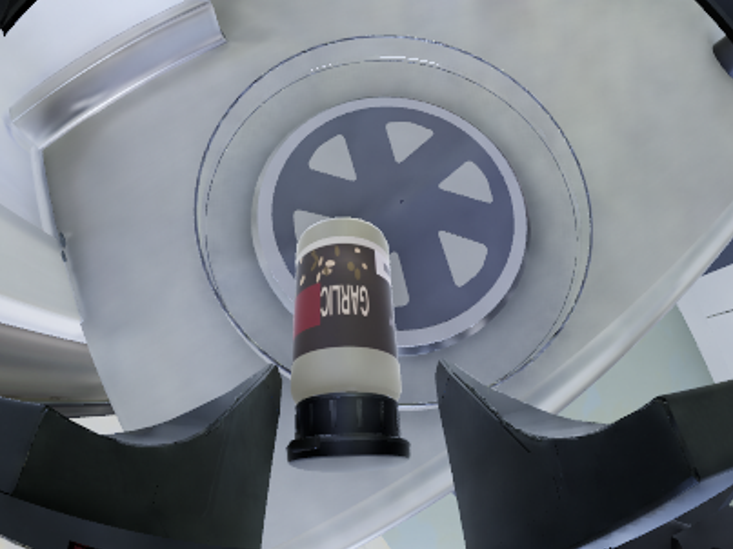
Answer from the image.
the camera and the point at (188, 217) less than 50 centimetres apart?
yes

